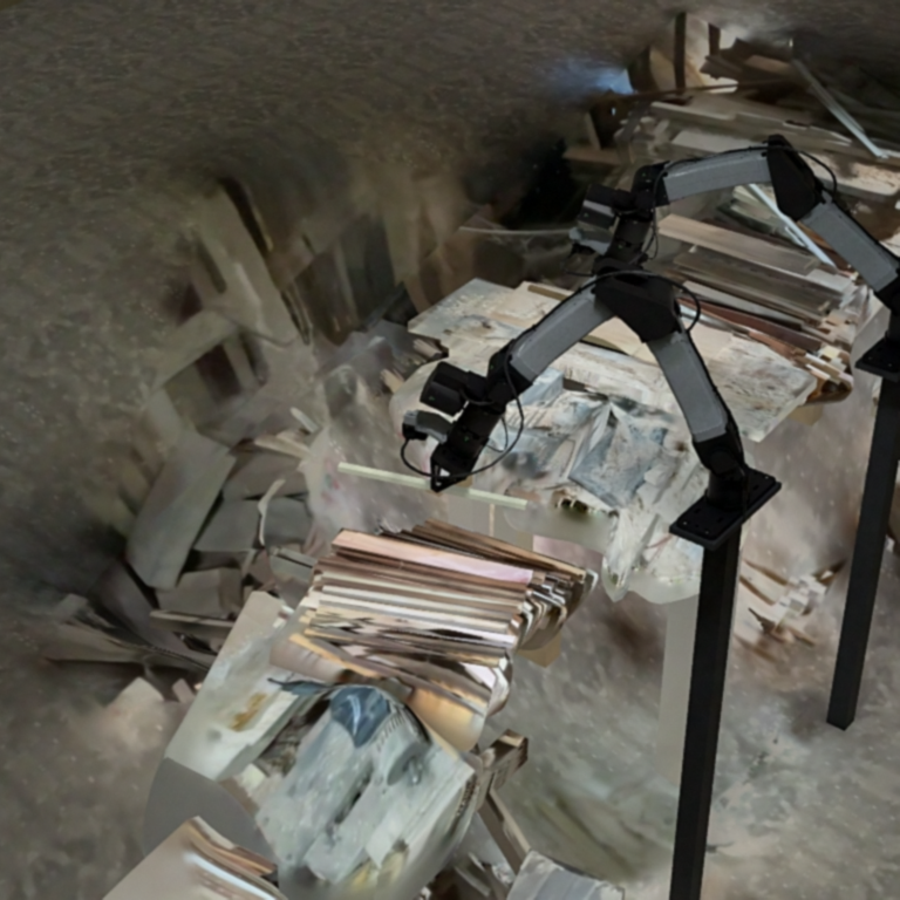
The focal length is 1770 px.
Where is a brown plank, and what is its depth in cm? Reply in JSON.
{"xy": [824, 301], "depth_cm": 336.9}
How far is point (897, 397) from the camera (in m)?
3.199
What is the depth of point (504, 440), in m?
3.049
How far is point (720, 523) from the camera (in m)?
2.731
